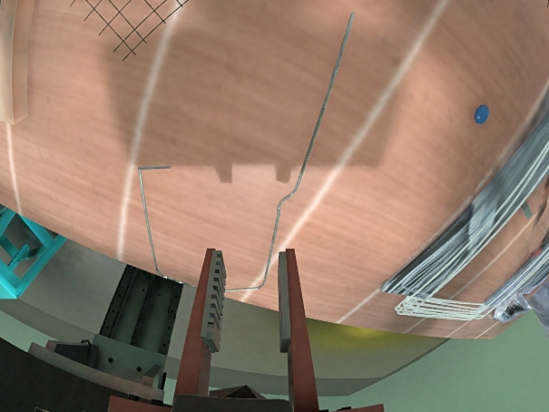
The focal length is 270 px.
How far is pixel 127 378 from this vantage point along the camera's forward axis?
1.152 feet

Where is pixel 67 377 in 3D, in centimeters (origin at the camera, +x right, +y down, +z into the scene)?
(-19.8, 16.7, 17.3)

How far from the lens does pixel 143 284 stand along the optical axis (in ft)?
1.884

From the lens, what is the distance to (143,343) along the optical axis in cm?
46.9

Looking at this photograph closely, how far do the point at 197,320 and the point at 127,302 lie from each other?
55.1 cm

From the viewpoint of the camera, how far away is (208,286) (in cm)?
10.3

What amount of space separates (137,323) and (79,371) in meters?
0.306

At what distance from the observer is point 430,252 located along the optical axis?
0.196 m

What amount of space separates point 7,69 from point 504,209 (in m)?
0.364

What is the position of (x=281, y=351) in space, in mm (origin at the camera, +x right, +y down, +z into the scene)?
(3, 58, 99)

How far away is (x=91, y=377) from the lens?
189 mm

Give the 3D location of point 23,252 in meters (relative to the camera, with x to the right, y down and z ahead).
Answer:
(-1.577, 0.298, 1.183)

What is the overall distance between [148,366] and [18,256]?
1595mm

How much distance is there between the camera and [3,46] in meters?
0.080

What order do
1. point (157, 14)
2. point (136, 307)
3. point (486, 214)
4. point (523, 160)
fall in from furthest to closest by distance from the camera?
point (136, 307) > point (486, 214) > point (523, 160) > point (157, 14)

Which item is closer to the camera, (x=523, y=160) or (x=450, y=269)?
(x=523, y=160)

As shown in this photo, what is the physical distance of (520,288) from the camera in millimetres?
259

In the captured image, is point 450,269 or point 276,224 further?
point 450,269

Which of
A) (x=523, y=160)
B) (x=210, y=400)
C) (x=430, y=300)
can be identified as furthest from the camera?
(x=430, y=300)

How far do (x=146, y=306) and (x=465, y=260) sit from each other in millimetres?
560

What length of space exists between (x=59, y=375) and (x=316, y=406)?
262 millimetres

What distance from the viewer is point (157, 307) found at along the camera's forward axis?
54.6cm
